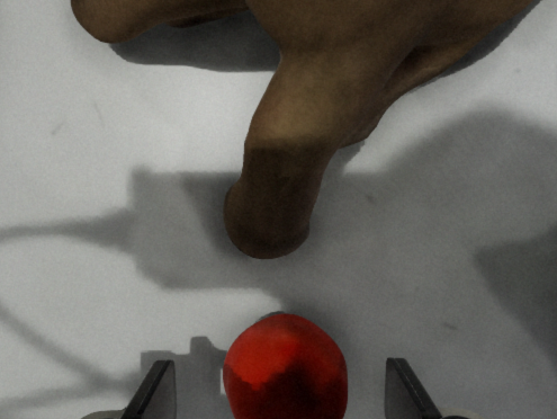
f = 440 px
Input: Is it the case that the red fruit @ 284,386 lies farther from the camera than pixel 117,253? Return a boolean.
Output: false
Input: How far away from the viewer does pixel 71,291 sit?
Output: 17.9 cm
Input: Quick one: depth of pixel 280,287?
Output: 17.8 cm
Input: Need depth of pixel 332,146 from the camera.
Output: 12.0 cm
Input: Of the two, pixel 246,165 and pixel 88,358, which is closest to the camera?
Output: pixel 246,165
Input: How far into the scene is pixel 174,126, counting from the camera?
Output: 17.2 cm
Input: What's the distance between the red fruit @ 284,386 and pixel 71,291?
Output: 9.9 cm
